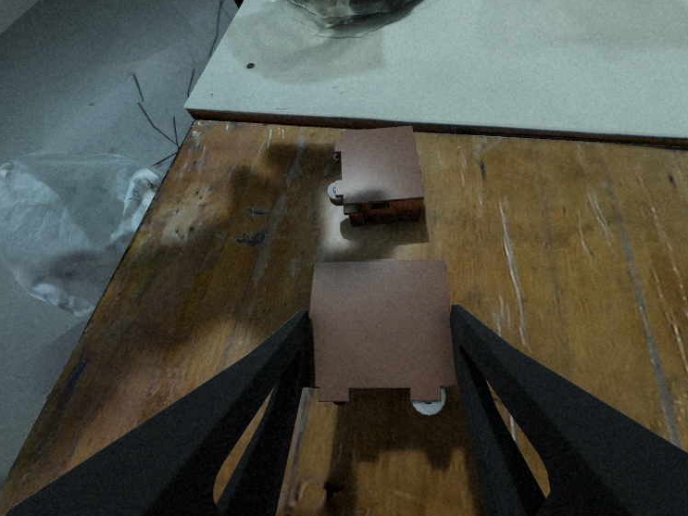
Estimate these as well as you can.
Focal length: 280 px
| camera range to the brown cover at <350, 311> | 11.5 cm |
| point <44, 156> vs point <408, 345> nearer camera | point <408, 345> |
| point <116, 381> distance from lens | 18.4 cm |
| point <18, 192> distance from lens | 64.2 cm |
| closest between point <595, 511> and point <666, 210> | point <595, 511> |
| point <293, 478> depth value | 15.1 cm |
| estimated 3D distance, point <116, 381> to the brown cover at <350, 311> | 15.0 cm |
